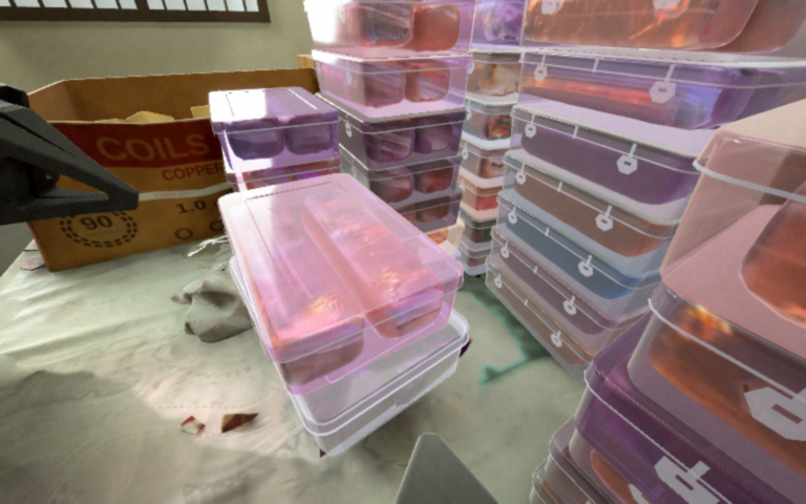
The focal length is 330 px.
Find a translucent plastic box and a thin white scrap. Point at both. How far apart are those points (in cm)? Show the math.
Translucent plastic box: pixel (370, 395), depth ≈ 15.1 cm
Thin white scrap: pixel (194, 251), depth ≈ 45.9 cm
Offset across the image ≈ 28.7 cm
Depth offset = 45.9 − 15.1 = 30.8 cm
Straight-line distance = √(offset across the image² + depth offset²) = √(28.7² + 30.8²) = 42.1 cm
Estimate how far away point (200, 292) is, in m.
0.32
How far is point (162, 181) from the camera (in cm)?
39.3
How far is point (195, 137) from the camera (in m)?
0.38
